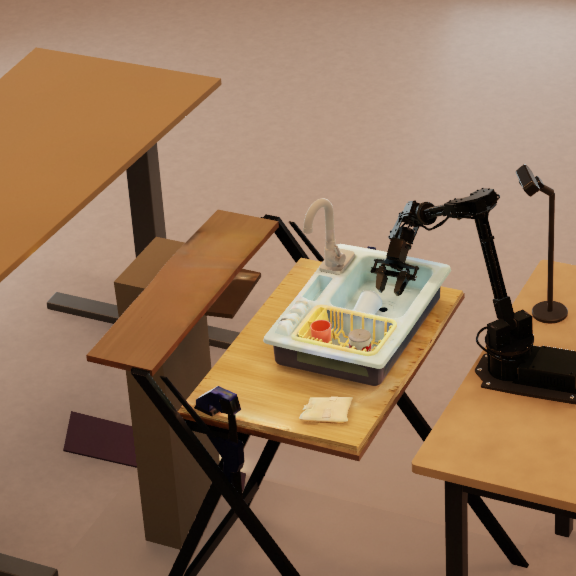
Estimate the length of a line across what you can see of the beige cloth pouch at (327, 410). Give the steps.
True size ~ 8.7 cm
Edge pixels: (305, 410), (349, 410)
Size in the image = 349 - 305 = 44 px
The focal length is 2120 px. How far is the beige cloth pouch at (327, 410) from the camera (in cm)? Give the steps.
Distance from the camera = focal length * true size / size in the image = 2120 * 8.7 / 44 = 419.2 cm
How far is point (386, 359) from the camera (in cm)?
423.4
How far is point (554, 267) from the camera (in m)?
4.652
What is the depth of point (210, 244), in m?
4.643
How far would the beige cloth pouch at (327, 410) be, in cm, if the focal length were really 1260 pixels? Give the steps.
Distance from the camera = focal length * true size / size in the image = 1260 * 8.7 / 44 = 249.1 cm
